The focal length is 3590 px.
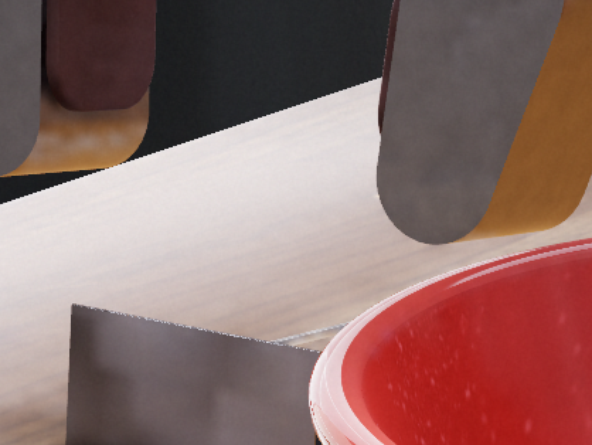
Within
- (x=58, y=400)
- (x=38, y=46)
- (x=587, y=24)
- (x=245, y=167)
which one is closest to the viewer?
(x=587, y=24)

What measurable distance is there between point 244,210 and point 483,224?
0.21 meters

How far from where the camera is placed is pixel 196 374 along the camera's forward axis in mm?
597

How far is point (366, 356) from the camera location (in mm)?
484

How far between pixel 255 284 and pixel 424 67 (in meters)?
0.16

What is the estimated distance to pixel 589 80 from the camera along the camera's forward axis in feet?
1.85

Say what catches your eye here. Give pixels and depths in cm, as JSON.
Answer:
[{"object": "clip", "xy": [174, 386], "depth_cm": 60.0}]

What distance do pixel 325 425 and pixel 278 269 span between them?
0.870ft

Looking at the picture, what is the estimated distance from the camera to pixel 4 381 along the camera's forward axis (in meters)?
0.65

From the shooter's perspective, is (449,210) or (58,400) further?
(58,400)

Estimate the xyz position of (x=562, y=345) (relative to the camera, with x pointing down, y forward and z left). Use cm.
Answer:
(1.8, 52.7, -3.9)

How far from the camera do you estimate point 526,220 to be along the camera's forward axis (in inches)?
22.42

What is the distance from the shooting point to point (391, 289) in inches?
27.82

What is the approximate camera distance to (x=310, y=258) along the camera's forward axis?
729 mm

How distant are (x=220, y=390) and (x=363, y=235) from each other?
155mm

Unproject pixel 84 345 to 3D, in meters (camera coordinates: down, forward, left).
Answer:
(0.021, 0.610, 0.036)

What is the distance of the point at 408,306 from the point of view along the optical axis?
19.86 inches

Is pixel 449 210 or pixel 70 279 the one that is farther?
pixel 70 279
